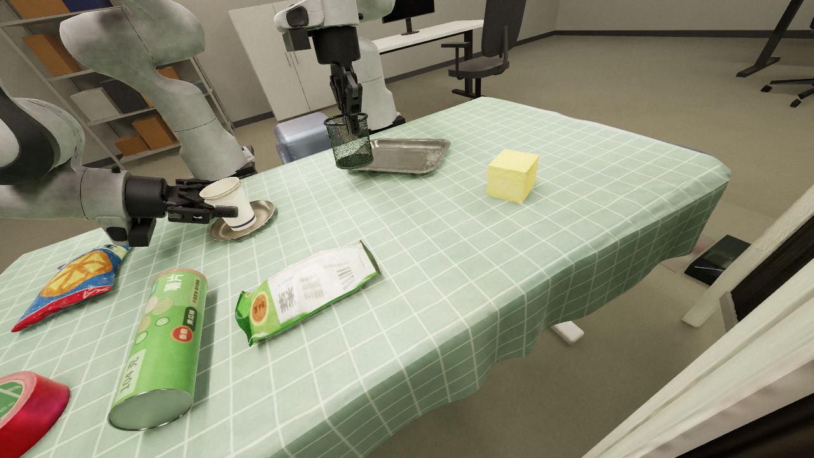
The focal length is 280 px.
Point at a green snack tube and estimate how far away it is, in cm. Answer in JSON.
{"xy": [152, 371], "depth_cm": 29.7}
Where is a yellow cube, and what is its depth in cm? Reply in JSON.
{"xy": [515, 169], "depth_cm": 49.3}
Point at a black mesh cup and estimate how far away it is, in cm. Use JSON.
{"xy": [353, 163], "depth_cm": 61.3}
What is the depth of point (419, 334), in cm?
35.5
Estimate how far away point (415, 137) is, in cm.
84.1
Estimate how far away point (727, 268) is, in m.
0.840
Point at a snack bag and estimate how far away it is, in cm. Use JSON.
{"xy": [79, 276], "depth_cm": 49.2}
